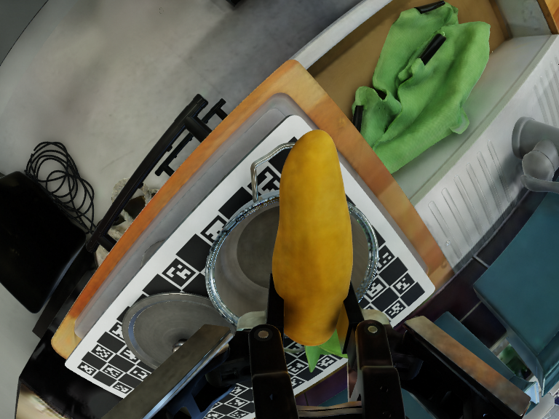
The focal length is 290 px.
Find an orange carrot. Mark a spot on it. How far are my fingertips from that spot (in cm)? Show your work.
Where the fingertips would meet: pixel (308, 285), depth ~ 14.5 cm
Orange carrot: pixel (309, 309), depth ~ 11.4 cm
Ahead = object depth - fingertip depth = 11.4 - 14.5 = -3.1 cm
Right of the fingertips ~ -0.2 cm
Down from the fingertips ~ 0.2 cm
Total distance = sqrt(ahead**2 + right**2 + down**2) = sqrt((-3.1)**2 + (-0.2)**2 + 0.2**2) = 3.1 cm
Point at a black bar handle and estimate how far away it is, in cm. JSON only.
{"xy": [164, 167], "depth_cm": 56.4}
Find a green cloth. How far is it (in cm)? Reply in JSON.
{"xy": [399, 126], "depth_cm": 28.9}
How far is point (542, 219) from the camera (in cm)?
19.4
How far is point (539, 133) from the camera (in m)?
0.193
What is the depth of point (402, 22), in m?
0.242
